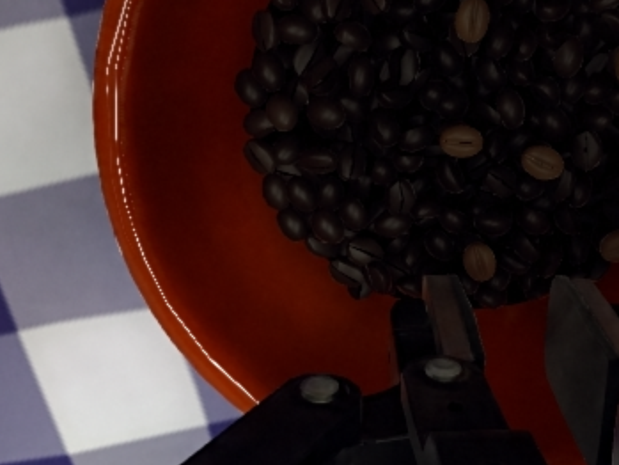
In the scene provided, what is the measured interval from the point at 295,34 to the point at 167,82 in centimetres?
3.4

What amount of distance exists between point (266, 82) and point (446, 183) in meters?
0.05

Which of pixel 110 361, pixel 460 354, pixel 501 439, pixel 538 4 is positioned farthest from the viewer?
pixel 110 361

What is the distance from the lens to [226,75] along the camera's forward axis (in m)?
0.20

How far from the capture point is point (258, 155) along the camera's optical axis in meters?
0.21

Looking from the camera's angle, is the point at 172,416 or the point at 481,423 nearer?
the point at 481,423

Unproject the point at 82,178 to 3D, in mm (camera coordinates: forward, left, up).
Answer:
(230, 61, 15)

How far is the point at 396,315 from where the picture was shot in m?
0.15

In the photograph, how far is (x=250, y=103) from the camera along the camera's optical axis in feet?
0.67

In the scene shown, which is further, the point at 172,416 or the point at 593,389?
the point at 172,416

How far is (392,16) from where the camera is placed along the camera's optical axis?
19.8 cm

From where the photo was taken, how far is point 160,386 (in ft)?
0.82

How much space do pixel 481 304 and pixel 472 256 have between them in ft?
0.06

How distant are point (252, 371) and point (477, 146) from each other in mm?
72

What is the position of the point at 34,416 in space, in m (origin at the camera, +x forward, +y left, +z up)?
(0.255, 0.082, -0.055)

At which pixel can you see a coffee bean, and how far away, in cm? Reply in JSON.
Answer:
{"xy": [481, 252], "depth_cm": 20.4}

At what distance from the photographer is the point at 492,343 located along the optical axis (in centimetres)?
22.1

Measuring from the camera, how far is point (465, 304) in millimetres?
150
